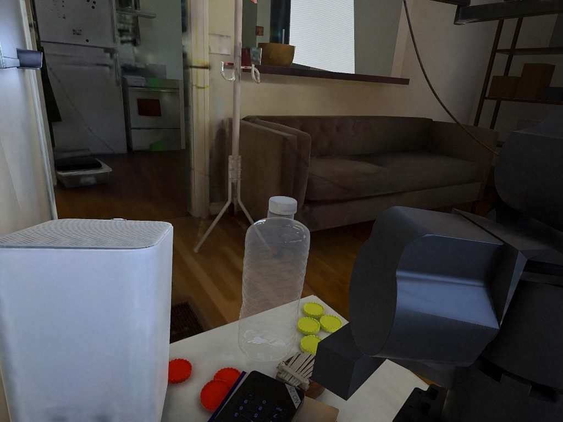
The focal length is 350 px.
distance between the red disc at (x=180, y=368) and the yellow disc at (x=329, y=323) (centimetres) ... 20
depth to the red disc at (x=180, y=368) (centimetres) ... 39
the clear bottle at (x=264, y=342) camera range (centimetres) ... 40
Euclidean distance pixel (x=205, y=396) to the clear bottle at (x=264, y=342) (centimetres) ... 8
